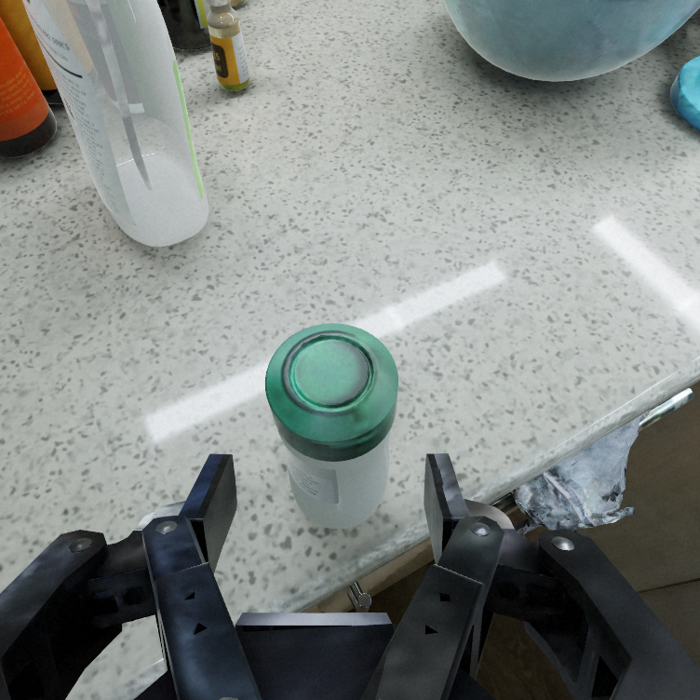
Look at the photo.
Q1. Identify the one closer to the camera: the light blue bowl at (640, 17) or the small bottle at (236, 60).
1: the small bottle 2: the light blue bowl
A1. 2

Q2. dist the spot at (85, 366) to the clear spray bottle at (89, 45)?
1: 1.4 in 2: 2.9 in 3: 6.2 in
A2. 3

Q3. What's the depth of the clear spray bottle at (89, 45) in this frame?
1: 9.0 in 2: 19.3 in
A3. 1

Q4. Can you tell how far the spot at (590, 694) is from the camera?
1: 4.0 in 2: 1.9 in 3: 0.9 in 4: 0.4 in
A4. 1

